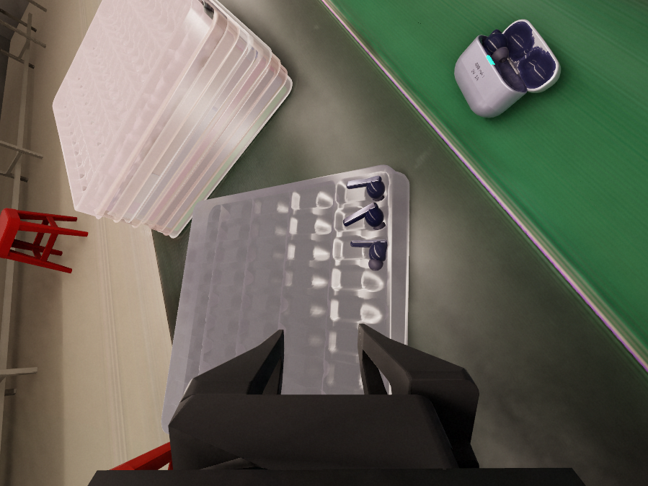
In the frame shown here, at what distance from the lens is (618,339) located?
0.632 ft

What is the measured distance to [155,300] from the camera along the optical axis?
1790 millimetres

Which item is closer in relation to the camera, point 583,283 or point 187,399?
point 187,399

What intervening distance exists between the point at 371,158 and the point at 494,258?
0.437 feet

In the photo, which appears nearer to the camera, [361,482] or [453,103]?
[361,482]

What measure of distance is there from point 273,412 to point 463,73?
264mm

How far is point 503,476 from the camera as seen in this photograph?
73 mm

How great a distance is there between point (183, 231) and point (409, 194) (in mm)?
309

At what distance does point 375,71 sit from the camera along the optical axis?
320 millimetres

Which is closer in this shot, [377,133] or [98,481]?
[98,481]

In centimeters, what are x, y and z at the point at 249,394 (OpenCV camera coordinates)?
(-2.1, 4.2, 9.4)

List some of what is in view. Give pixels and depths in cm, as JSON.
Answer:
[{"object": "stacked trays", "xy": [135, 167], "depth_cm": 34.8}, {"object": "dark blue earbud", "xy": [379, 188], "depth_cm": 27.0}, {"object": "earbud case", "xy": [500, 83], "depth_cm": 22.8}]

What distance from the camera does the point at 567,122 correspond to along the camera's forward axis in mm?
229

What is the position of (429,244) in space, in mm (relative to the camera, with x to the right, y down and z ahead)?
(80, 1, 259)

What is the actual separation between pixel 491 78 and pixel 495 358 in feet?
0.614

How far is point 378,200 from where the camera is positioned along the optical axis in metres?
0.276

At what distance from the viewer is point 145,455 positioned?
107.5cm

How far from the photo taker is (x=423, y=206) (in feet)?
0.879
